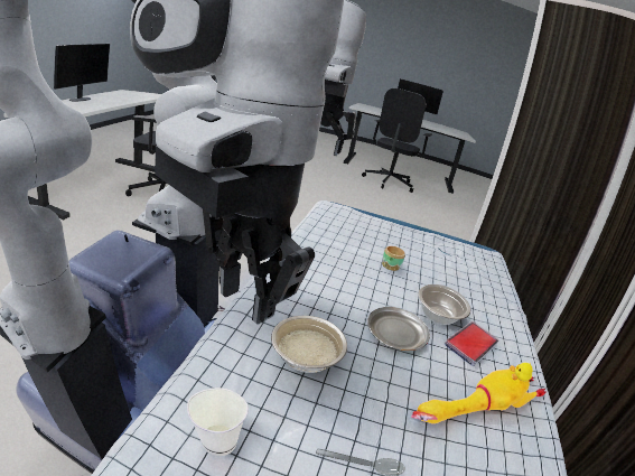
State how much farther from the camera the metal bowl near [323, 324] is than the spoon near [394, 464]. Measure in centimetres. 21.2 cm more distance.
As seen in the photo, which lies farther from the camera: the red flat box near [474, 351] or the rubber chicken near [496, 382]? The red flat box is farther.
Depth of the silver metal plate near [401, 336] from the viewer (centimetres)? The depth is 73.7 cm.
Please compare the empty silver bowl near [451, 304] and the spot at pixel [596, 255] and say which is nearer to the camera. The empty silver bowl near [451, 304], it seems.
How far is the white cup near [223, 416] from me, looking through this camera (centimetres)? Close to 46.8 cm.
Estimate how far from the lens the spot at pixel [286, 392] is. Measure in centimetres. It's roughly 56.2 cm from the lens.
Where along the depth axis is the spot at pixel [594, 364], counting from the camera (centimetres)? Maybe 75.7 cm.
